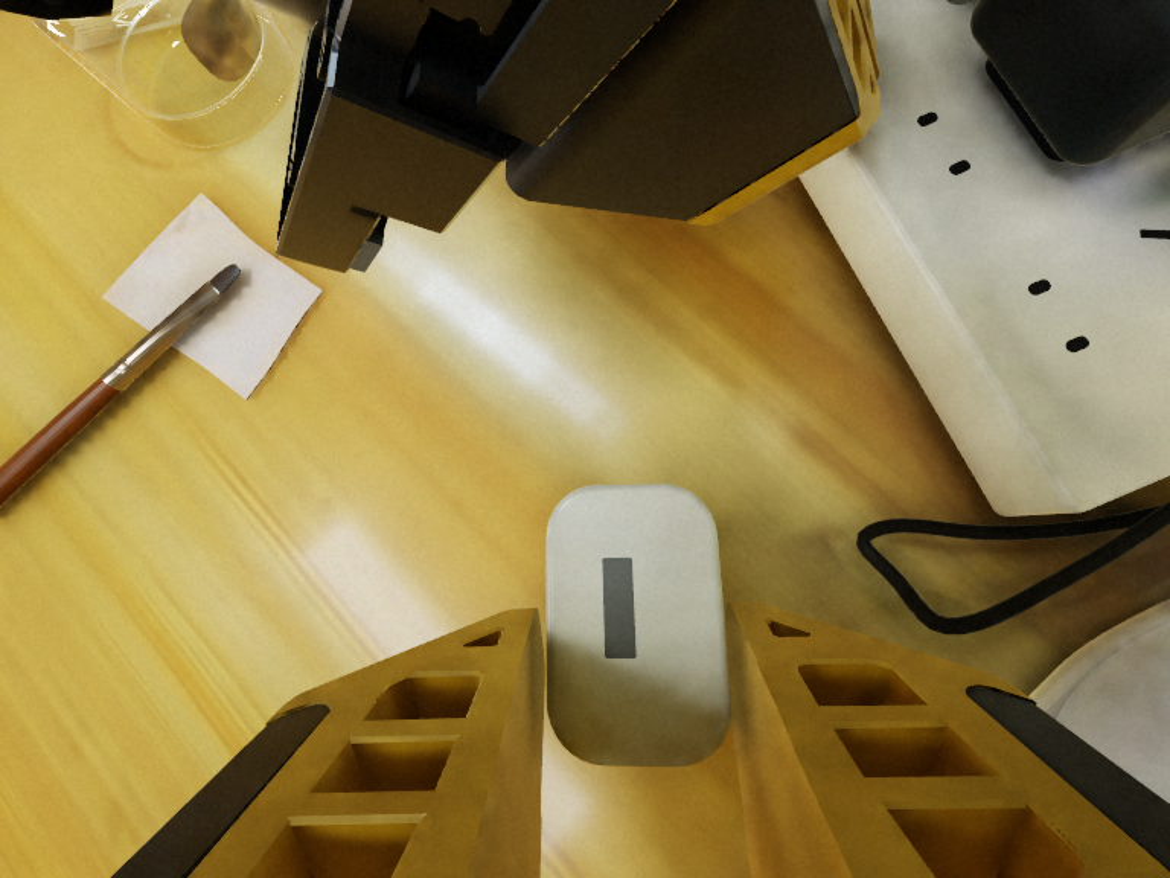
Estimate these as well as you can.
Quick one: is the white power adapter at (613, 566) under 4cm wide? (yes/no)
Yes
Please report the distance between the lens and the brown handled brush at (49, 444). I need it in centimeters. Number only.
16.1
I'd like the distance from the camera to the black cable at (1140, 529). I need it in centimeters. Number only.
11.5
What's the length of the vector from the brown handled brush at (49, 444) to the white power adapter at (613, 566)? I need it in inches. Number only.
6.6
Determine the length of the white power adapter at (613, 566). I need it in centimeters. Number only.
3.7
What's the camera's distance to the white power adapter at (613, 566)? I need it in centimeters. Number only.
8.5
